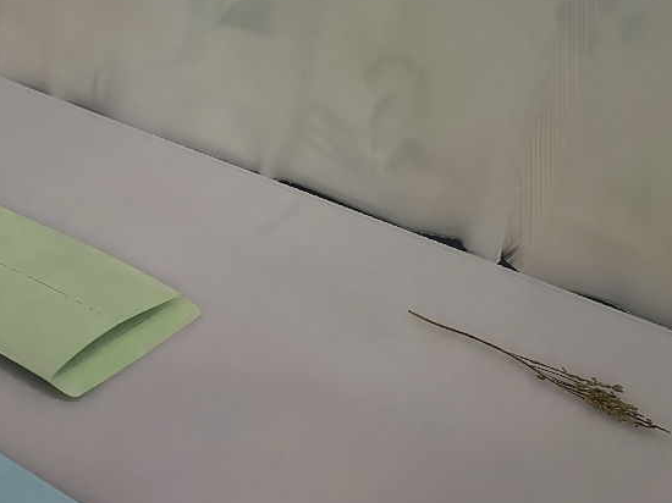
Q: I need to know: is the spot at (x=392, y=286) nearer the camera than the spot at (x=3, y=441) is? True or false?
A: False.
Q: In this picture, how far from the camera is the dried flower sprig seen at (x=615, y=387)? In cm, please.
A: 64.1 centimeters.
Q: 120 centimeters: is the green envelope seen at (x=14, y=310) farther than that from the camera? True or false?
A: False.
